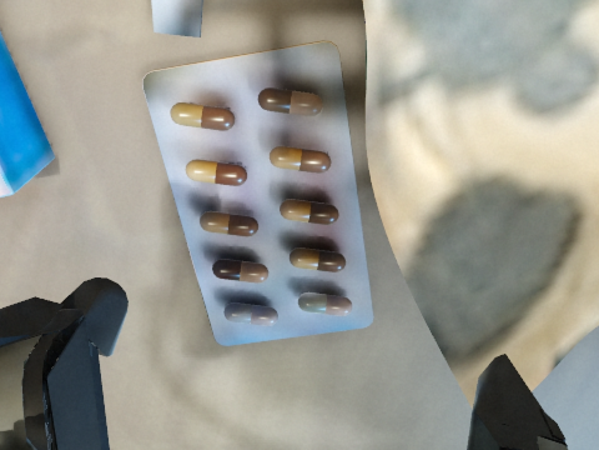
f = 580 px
### Would the surface at (267, 364) be more than 40 cm from the camera in this shot? (yes/no)
no

### Would the small blister pack at (251, 213) be more than 7.2 cm from the camera in this shot? (yes/no)
yes

### Would the surface at (418, 178) be more than 7 cm from the camera in this shot? (yes/no)
yes

### Would the surface at (365, 380) be more than 50 cm from the camera in this shot? (yes/no)
no

### Would the surface at (97, 315) be more than 4.2 cm from the camera in this shot? (yes/no)
yes

### Would the surface at (298, 405) be more than 40 cm from the camera in this shot? (yes/no)
no

